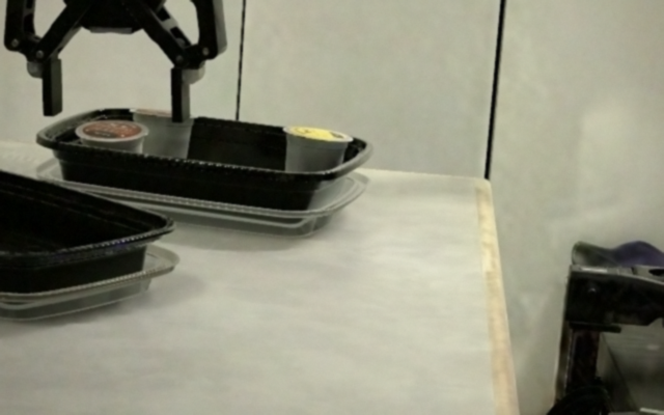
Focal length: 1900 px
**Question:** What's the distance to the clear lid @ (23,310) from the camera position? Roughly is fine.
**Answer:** 1.0m

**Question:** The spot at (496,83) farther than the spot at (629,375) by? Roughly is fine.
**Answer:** 1.7m

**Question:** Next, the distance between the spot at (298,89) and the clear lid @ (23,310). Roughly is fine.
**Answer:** 1.8m

